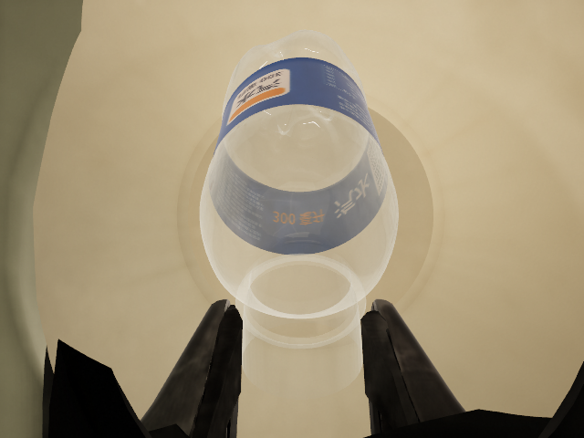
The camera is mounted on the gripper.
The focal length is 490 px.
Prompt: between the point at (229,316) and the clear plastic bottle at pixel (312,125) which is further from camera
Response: the clear plastic bottle at pixel (312,125)

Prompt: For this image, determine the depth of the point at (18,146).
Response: 17 millimetres

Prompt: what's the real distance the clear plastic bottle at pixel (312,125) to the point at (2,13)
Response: 118 millimetres

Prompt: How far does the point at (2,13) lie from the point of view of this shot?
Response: 15 millimetres

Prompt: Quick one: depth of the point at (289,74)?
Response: 165 millimetres

